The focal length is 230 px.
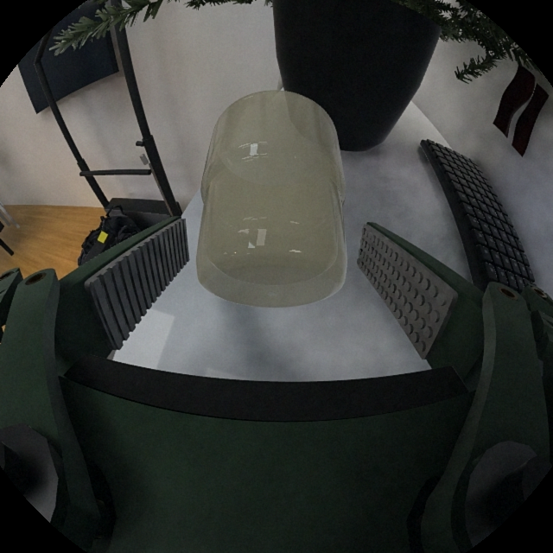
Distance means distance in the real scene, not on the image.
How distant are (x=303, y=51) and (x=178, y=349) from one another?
243mm

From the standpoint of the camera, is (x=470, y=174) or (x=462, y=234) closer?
(x=462, y=234)

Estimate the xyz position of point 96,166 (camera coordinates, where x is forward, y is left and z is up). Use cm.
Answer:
(119.6, 132.4, 81.0)

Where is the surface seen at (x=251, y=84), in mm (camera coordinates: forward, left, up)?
(707, 104, 782)

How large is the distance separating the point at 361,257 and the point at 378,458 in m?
0.101

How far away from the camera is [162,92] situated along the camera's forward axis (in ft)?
2.453

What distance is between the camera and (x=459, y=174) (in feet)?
0.645

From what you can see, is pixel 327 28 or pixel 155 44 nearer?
pixel 327 28

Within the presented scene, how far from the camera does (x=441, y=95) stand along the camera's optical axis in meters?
0.306

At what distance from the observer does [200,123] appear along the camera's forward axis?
899 millimetres

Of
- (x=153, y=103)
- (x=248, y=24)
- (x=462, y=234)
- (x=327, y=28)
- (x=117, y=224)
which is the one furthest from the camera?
(x=117, y=224)

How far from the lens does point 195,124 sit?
909mm

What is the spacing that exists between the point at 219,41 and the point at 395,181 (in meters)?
0.942

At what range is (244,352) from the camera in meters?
0.118

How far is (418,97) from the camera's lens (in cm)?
41.8

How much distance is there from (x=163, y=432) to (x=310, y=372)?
0.107 metres

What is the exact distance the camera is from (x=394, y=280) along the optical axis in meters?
0.074
